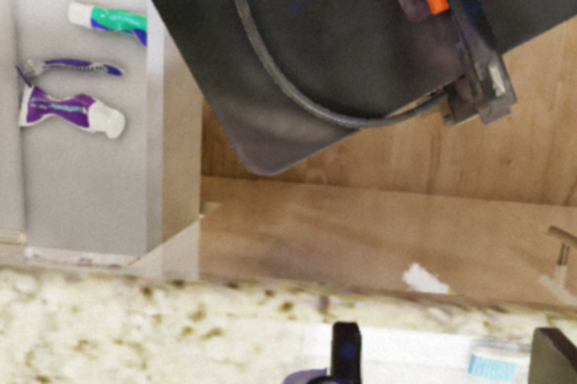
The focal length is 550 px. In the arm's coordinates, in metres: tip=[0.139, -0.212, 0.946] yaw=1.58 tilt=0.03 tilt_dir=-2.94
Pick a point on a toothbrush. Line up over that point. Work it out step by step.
Toothbrush: at (491, 366)
Spot straight below the gripper: (360, 156)
Error right in the image ~ 0.043 m
Error up in the image ~ -0.048 m
Image right, in the arm's axes = (cos(yaw), sin(yaw)) = (cos(1.58), sin(1.58)) = (-0.009, 1.000)
Image up, in the arm's axes = (-sin(yaw), cos(yaw)) = (-1.000, -0.009)
Move = error right * image right + error up * image up = 0.043 * (-0.009, 1.000) + (-0.048) * (-1.000, -0.009) = (0.048, 0.043) m
Target = tip + move = (0.139, -0.212) + (0.048, 0.043) = (0.187, -0.169) m
Length of the move = sqrt(0.048**2 + 0.043**2) = 0.064 m
Lined up before the move (within 0.02 m)? 0.064 >= 0.02, so no
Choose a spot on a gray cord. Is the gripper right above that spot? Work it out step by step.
Gray cord: at (322, 113)
Spot straight below the gripper: (360, 156)
Error right in the image ~ -0.044 m
Error up in the image ~ 0.071 m
Image right, in the arm's axes = (cos(yaw), sin(yaw)) = (cos(1.58), sin(1.58)) = (-0.009, 1.000)
Image up, in the arm's axes = (-sin(yaw), cos(yaw)) = (-1.000, -0.009)
Move = error right * image right + error up * image up = -0.044 * (-0.009, 1.000) + 0.071 * (-1.000, -0.009) = (-0.071, -0.045) m
Target = tip + move = (0.139, -0.212) + (-0.071, -0.045) = (0.068, -0.257) m
Length of the move = sqrt((-0.071)**2 + (-0.045)**2) = 0.084 m
Lined up (within 0.02 m)? 0.084 >= 0.02, so no
